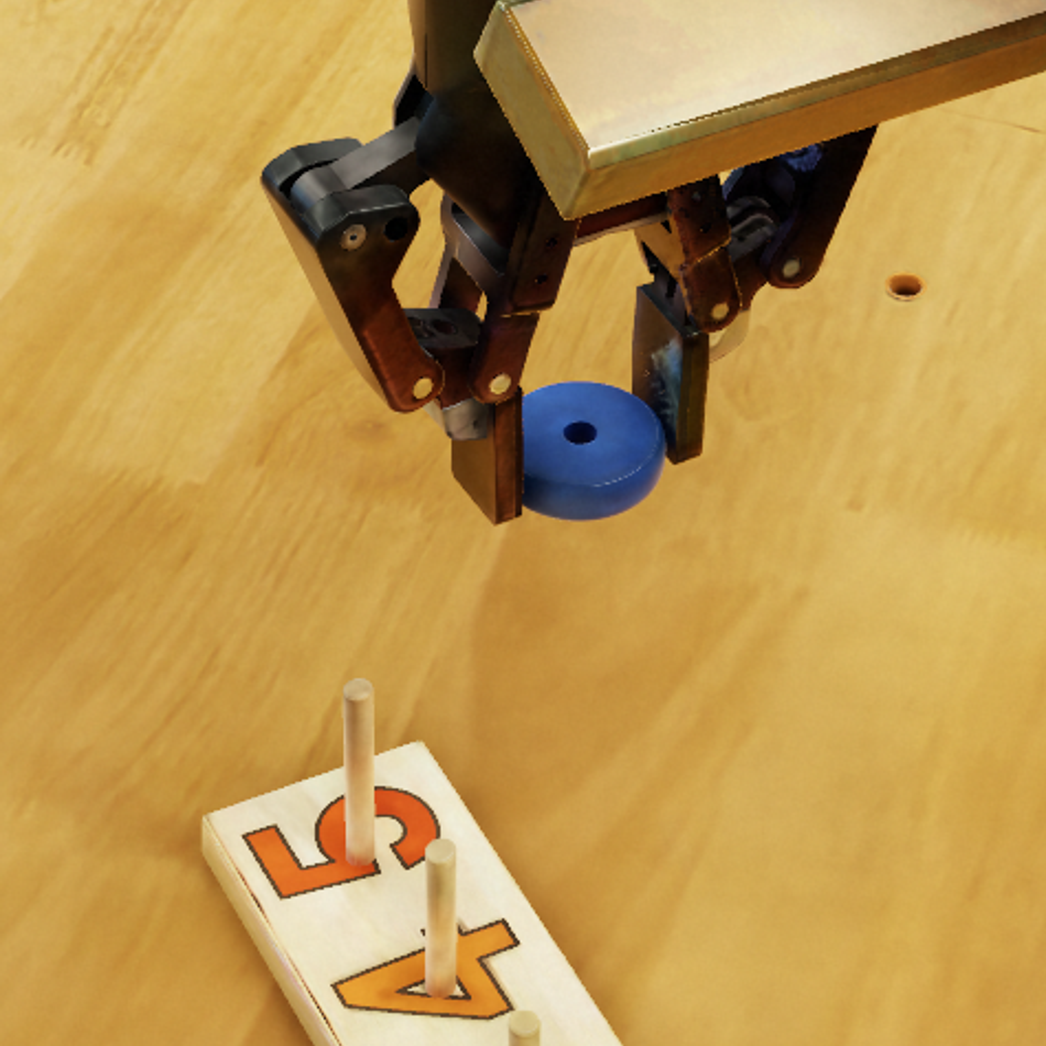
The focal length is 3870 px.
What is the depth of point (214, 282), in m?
1.019
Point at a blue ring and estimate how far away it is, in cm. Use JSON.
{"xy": [608, 432], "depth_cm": 86.4}
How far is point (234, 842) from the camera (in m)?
0.856
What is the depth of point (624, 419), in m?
0.868
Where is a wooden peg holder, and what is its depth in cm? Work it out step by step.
Pixel: (351, 912)
Edge pixels: (302, 1025), (517, 884)
Span in pixels = √((517 - 302)² + (1025 - 884)²) = 257 px
Physical span ≈ 5.7 cm
Distance = focal length · physical span / span in pixels = 3870 · 5.7 / 257 = 85.8 cm
